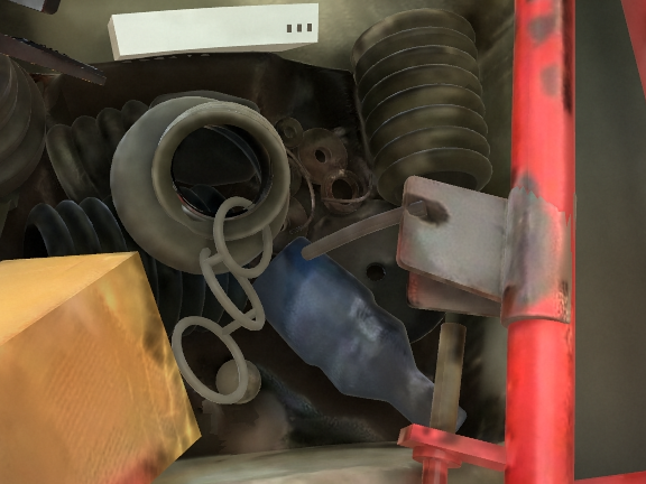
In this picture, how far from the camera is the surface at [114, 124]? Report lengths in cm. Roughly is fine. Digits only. 64
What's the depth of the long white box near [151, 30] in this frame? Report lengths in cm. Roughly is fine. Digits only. 63
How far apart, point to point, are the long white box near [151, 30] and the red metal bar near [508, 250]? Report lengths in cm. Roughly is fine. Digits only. 29
